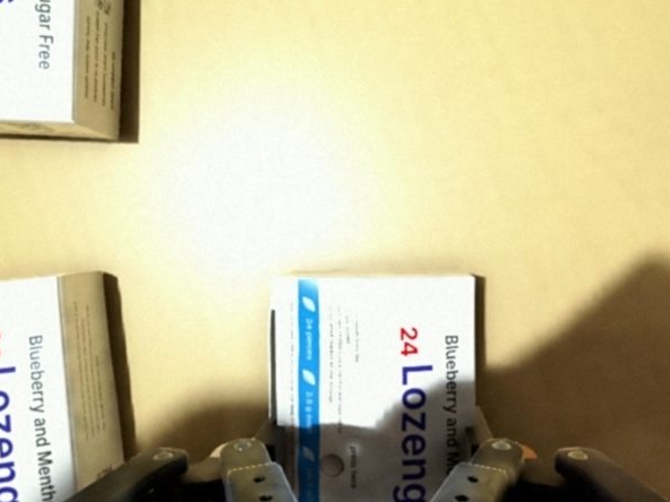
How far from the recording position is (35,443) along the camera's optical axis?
0.17 m

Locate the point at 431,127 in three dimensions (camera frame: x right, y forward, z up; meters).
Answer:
(0.037, 0.186, 0.046)

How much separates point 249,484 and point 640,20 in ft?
0.65

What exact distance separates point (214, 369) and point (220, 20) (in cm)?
12.9

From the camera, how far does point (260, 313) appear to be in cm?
19.6

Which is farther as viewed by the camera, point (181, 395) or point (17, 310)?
point (181, 395)

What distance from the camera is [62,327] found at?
0.18 meters

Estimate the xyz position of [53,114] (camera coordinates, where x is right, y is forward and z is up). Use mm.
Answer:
(-86, 172, 43)

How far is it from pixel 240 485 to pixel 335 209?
0.10 meters

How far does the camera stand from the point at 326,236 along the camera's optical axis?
19.2cm

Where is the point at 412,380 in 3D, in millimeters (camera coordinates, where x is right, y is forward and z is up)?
(25, 157, -40)

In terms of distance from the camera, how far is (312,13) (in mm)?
190

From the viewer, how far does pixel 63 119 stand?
17.2 centimetres

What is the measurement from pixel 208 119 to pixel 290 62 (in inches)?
1.44

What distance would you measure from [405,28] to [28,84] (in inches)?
4.90

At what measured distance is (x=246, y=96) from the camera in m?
0.19

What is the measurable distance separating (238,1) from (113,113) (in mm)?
61

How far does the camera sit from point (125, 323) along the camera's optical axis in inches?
7.96

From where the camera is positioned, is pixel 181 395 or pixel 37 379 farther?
pixel 181 395

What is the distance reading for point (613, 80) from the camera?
0.18 meters
